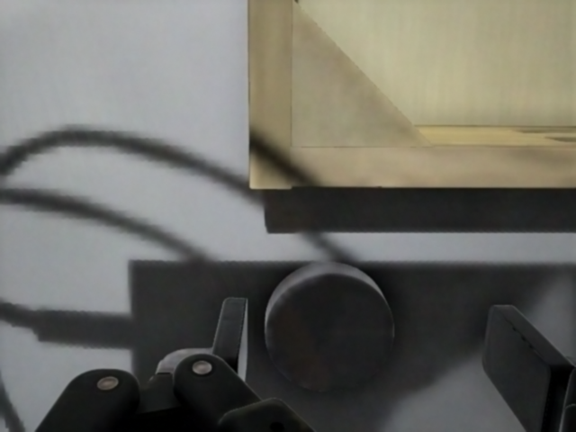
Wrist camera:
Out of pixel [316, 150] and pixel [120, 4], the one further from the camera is pixel [120, 4].
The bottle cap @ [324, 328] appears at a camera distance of 6.4 inches.
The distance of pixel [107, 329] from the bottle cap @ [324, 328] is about 2.8 inches.
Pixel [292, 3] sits 3.9 inches from the camera.
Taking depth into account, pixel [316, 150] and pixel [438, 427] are 5.0 inches apart.
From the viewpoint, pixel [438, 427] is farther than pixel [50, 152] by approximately 1.1 inches.
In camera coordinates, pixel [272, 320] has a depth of 6.4 inches.
